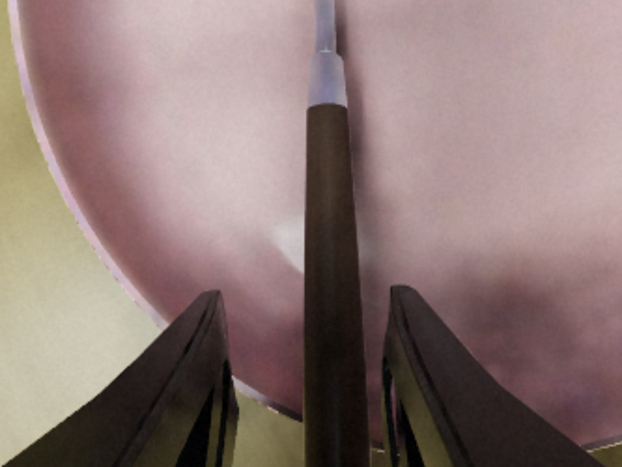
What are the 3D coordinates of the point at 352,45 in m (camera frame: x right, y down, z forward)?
(0.011, -0.049, 0.146)

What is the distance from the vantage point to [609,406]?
13.4cm

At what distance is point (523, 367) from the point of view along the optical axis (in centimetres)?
14.8

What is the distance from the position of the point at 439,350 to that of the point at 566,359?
0.285 ft

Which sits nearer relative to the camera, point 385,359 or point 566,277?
point 385,359

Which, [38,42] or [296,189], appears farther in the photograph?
[296,189]

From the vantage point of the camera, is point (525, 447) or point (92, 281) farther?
point (92, 281)

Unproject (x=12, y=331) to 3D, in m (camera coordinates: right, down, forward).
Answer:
(-0.080, 0.026, 0.161)

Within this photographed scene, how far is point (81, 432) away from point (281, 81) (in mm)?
106

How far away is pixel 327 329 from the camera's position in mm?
119

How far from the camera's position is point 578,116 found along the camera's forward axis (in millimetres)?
145

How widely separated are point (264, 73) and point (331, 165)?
3.8 centimetres

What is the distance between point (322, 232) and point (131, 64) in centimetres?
6.9

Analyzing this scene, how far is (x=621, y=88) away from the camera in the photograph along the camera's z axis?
14.4cm

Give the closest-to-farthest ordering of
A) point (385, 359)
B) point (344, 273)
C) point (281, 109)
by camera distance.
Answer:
1. point (385, 359)
2. point (344, 273)
3. point (281, 109)

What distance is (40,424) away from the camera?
6.42 inches

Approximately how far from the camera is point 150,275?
0.13 meters

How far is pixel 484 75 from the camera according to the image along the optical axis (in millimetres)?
145

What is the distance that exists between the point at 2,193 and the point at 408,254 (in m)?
0.11

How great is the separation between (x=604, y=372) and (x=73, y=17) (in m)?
0.16

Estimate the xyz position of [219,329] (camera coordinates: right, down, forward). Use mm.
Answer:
(-14, 15, 94)

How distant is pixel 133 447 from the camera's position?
0.06 meters

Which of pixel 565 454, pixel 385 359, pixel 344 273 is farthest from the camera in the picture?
pixel 344 273
